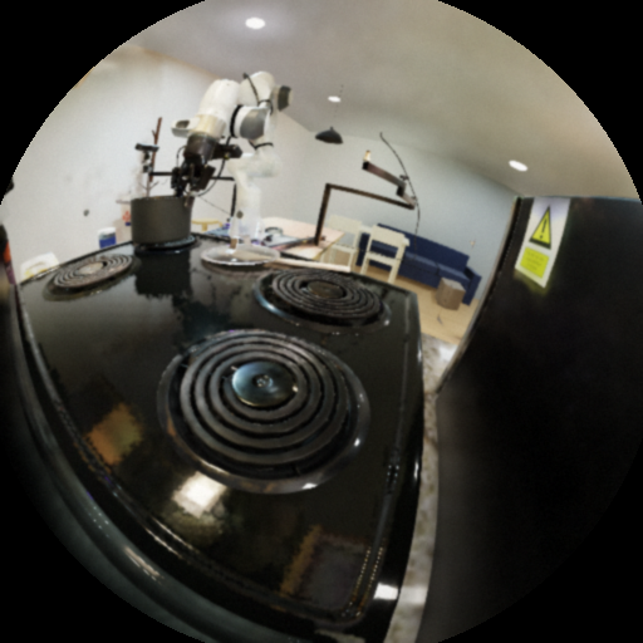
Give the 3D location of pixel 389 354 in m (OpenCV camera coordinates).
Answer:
(0.084, 0.041, 0.280)

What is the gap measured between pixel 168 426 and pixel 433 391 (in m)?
0.338

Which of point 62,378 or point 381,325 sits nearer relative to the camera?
point 62,378

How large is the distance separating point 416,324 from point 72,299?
1.846 ft

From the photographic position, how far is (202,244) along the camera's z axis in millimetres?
540

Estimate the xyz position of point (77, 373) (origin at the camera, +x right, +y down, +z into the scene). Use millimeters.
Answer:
(-237, 51, 136)

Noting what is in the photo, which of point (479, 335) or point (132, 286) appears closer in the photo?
point (479, 335)

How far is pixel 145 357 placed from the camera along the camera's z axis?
186 millimetres

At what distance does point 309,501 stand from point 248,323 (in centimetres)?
21.1

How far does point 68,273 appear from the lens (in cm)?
25.9

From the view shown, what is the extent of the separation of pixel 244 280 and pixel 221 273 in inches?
2.11

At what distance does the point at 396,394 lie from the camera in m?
0.220

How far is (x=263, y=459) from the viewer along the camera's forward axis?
0.420 feet

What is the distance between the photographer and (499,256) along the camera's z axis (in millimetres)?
205

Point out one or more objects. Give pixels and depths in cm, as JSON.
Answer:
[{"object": "clear lid", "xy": [246, 249], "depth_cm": 47.0}, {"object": "stove burner coil", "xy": [243, 393], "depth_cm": 17.1}]

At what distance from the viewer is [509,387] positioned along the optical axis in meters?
0.142

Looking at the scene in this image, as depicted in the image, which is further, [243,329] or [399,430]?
[243,329]

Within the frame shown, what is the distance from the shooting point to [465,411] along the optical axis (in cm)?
20.1
